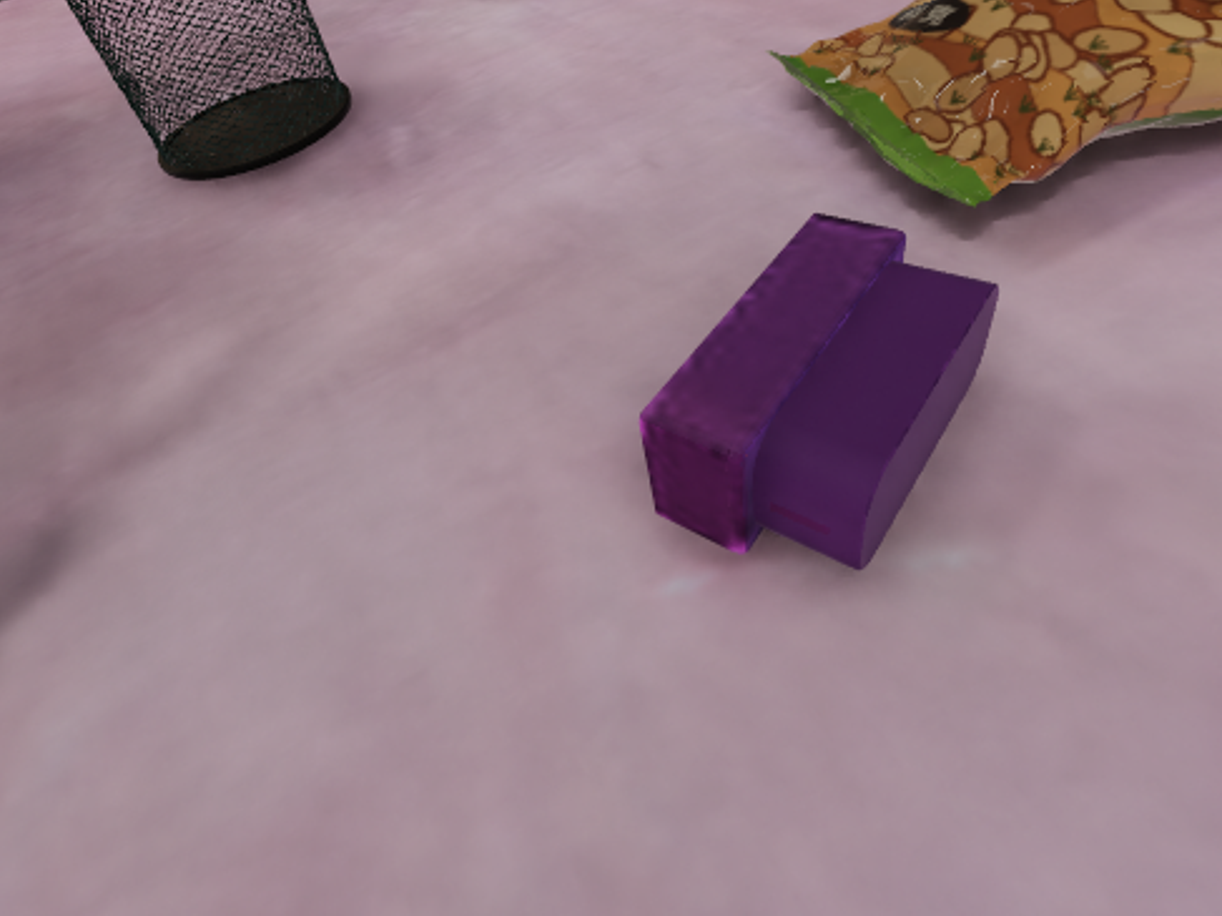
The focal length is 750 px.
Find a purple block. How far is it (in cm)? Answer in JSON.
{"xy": [804, 345], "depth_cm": 12.6}
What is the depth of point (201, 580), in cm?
15.4
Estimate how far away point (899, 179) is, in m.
0.20
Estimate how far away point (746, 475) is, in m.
0.12
